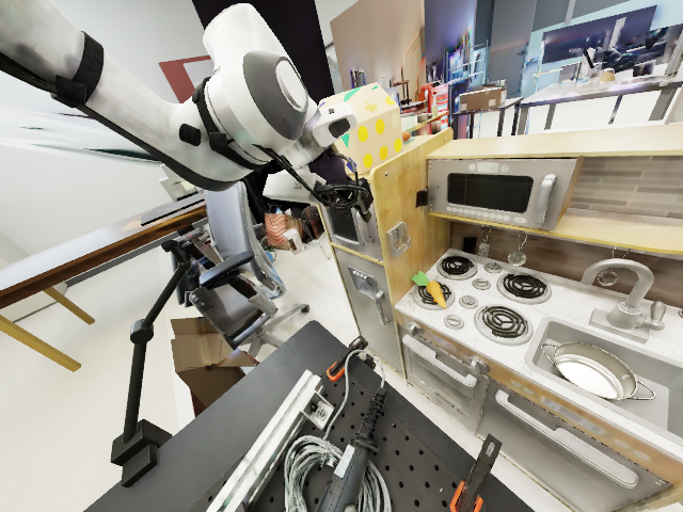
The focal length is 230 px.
Between the cardboard box near [201, 352] and the toy microwave door near [451, 189], the one lying at greater depth is the cardboard box.
The 3D distance between the silver pot near [594, 371] and the toy fridge door near [366, 299] comes to 63.7 centimetres.
The depth of the cabinet door near [542, 451] is 63.5 centimetres.
The estimated distance from the cabinet door near [542, 451] to the cardboard box near [201, 352] is 112.6 centimetres.
The direct distance between the point at [569, 225] and the toy oven door near [423, 361] works out to 62.1 centimetres.
Between the silver pot near [594, 371] and the toy oven door near [423, 361], the one closer to the camera is the silver pot.
In camera coordinates, the toy fridge door near [366, 299] has a depth of 91.4 centimetres.
